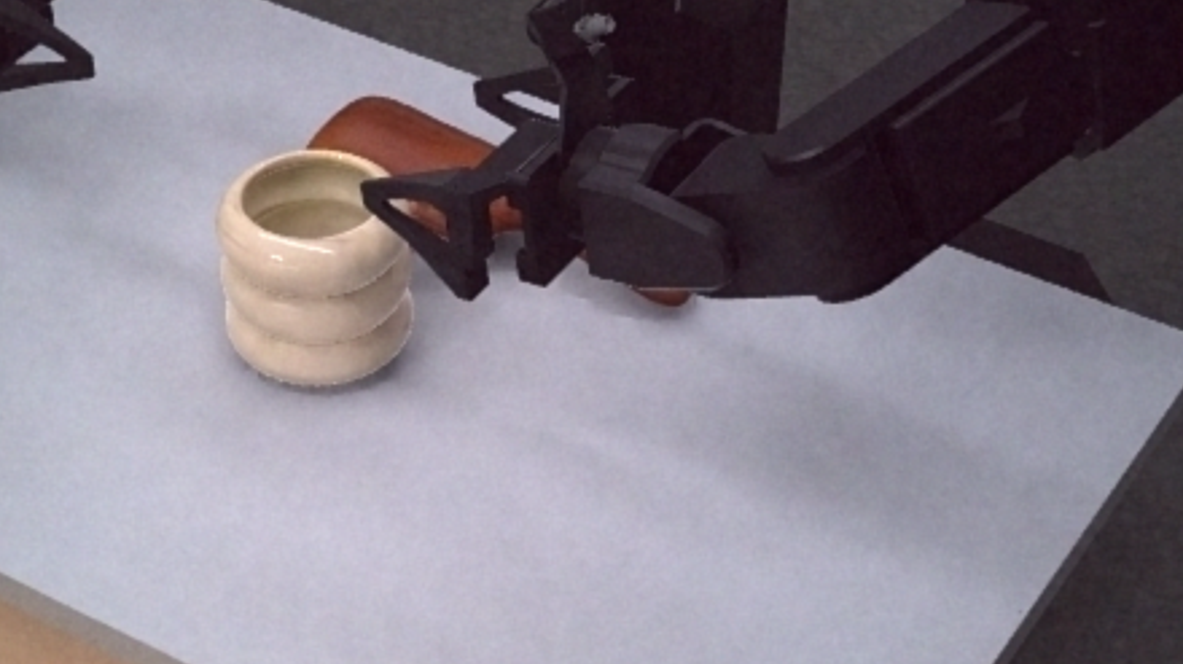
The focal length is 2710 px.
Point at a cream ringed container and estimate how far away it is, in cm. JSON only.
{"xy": [318, 248], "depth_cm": 141.5}
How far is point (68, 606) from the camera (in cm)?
135.5
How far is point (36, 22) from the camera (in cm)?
142.1
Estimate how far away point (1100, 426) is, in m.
1.450
